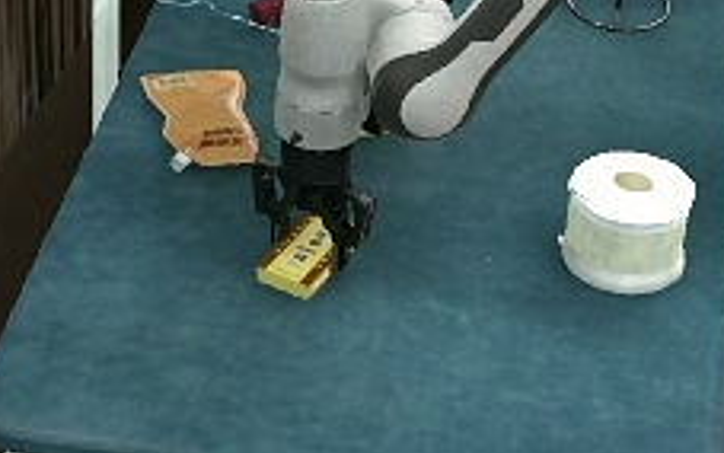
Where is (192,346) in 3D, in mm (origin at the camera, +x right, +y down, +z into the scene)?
(-170, 120, 2451)

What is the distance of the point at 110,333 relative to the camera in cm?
245.9

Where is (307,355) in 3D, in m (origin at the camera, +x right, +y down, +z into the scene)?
(-0.055, 0.130, 2.449)

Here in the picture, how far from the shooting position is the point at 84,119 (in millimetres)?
3248

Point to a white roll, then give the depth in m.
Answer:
[645,240], 2.527 m

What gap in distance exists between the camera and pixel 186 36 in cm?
291.7

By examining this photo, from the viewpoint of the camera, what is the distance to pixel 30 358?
2.420 meters

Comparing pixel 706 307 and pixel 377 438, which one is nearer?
pixel 377 438

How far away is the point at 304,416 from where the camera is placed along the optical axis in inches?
93.49

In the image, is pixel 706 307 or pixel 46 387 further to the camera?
pixel 706 307

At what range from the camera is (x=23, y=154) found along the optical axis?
3118 mm

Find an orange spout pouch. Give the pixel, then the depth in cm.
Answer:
(215, 97), 277.3 cm

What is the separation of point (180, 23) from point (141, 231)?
1.384 feet

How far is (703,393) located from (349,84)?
0.471 meters

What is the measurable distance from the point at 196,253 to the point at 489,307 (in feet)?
1.038

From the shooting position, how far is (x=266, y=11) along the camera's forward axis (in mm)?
2920

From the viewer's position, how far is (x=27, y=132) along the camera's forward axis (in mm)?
3108

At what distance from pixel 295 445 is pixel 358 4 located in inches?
16.91
